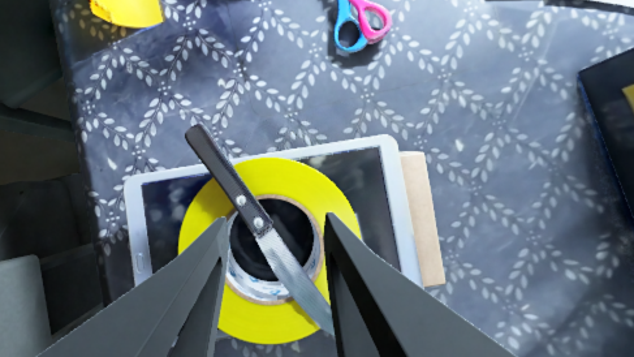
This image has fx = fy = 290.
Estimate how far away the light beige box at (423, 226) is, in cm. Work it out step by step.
True size ~ 12.4 cm
Edge pixels: (411, 151), (434, 285)
Size in the image = sqrt((434 - 411)**2 + (285 - 151)**2) = 136 px
Distance from the camera = focal length * true size / size in the image = 290 * 12.4 / 136 = 26.4 cm
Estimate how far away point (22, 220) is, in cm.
64.2
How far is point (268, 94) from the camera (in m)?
0.317
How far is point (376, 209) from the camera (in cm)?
26.4
